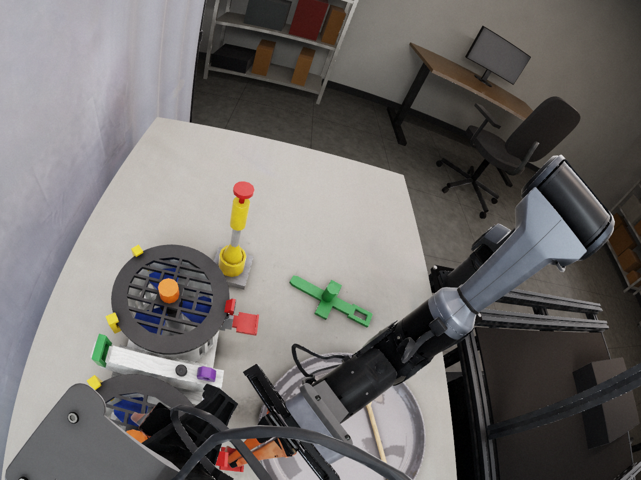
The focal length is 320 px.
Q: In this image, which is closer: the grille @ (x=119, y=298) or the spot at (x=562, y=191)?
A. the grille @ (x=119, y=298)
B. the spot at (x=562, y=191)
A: B.
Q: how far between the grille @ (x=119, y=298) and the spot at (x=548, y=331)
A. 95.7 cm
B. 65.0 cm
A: A.
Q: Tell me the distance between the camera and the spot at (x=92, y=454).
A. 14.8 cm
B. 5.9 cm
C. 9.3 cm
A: C.
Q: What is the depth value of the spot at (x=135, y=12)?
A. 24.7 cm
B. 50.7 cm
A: B.
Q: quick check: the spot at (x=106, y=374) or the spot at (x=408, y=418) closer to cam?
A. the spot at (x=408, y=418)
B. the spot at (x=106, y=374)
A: B.
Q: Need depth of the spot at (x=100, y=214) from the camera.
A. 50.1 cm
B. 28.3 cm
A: A.
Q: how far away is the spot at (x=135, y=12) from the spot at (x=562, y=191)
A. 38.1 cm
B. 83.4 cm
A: B.
